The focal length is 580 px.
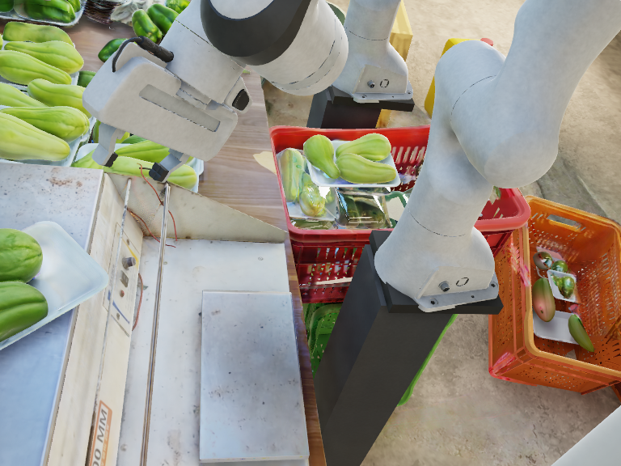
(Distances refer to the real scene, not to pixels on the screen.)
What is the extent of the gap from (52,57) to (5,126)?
310 millimetres

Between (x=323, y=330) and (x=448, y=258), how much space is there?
3.353 feet

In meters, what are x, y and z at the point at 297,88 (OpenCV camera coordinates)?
(-0.013, -0.147, 0.590)

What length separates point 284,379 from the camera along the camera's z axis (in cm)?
80.1

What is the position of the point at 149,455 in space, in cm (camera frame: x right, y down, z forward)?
(-20.1, 27.8, 72.3)

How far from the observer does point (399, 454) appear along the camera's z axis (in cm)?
174.0

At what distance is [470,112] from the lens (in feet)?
2.435

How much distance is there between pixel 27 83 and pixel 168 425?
70.4 cm

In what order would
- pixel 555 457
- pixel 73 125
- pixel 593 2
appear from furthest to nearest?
pixel 555 457 > pixel 73 125 > pixel 593 2

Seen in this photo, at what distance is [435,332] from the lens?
3.462ft

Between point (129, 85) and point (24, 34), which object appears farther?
point (24, 34)

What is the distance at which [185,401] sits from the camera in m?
0.783

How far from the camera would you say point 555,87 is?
692 mm

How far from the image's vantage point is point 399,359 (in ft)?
3.641

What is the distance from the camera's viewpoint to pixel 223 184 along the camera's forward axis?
1.103 m

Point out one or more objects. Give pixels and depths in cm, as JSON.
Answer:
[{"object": "green chayote", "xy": [315, 154], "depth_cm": 125.1}]

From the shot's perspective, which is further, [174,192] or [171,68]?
[174,192]

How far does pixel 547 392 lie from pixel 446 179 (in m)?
1.394
